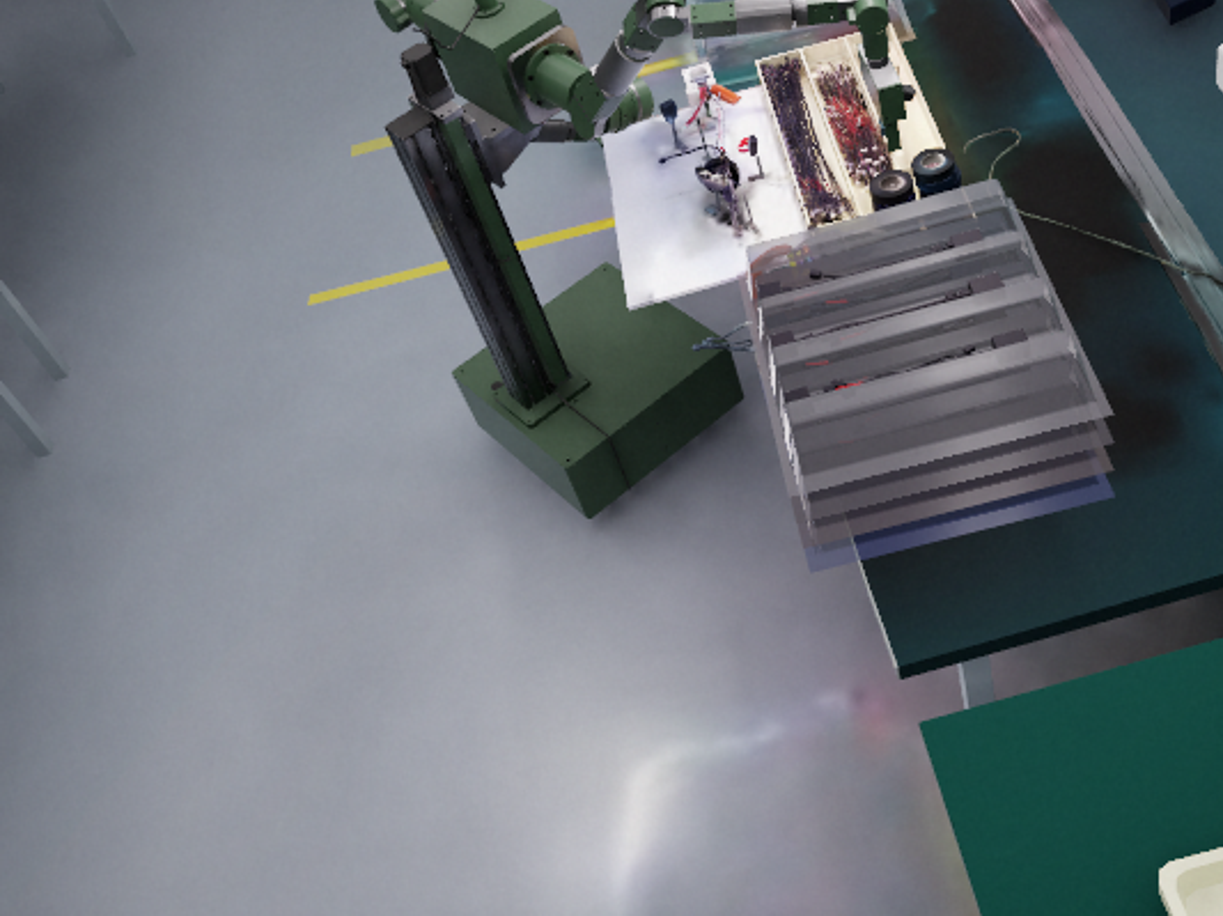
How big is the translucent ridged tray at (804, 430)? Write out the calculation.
Real span ≈ 47.2 cm
Opposite edges: (759, 372), (1057, 295)
Span in pixels = sqrt((1057 - 759)^2 + (372 - 295)^2) = 308 px
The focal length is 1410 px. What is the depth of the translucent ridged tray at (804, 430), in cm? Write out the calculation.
Distance = focal length * real span / span in pixels = 1410 * 47.2 / 308 = 216.1 cm
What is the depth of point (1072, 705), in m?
1.935
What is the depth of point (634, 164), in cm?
297.6
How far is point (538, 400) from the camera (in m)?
3.362
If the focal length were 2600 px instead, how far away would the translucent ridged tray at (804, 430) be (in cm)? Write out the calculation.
Distance = focal length * real span / span in pixels = 2600 * 47.2 / 308 = 398.4 cm
